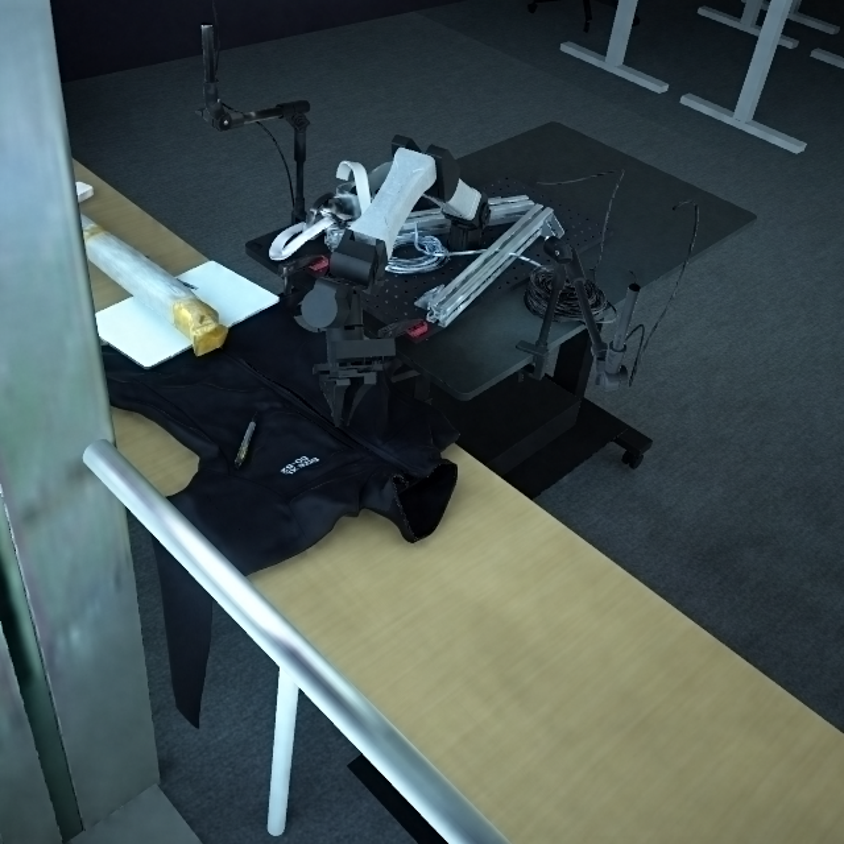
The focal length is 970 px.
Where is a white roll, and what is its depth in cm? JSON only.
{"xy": [197, 329], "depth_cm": 162.7}
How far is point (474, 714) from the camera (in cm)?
121.9
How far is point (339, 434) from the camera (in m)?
1.56
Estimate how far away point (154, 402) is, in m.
1.55
